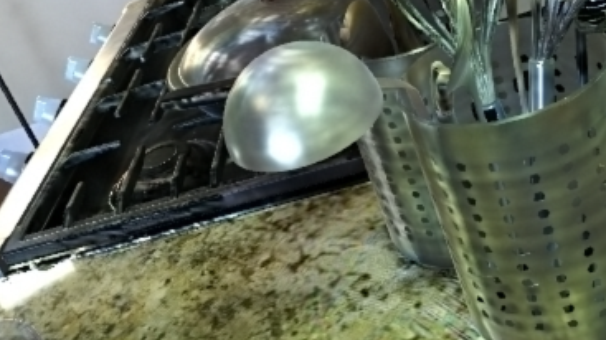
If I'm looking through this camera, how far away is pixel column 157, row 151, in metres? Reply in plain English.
Estimated at 0.967 m.
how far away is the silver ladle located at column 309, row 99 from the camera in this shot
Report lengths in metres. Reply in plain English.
That's 0.410 m.
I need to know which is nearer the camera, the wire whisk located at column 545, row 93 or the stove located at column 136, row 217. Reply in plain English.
That would be the wire whisk.
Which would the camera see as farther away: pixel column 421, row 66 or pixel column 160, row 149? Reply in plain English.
Pixel column 160, row 149 is deeper.
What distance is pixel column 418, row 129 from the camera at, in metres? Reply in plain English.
It's about 0.464 m away.
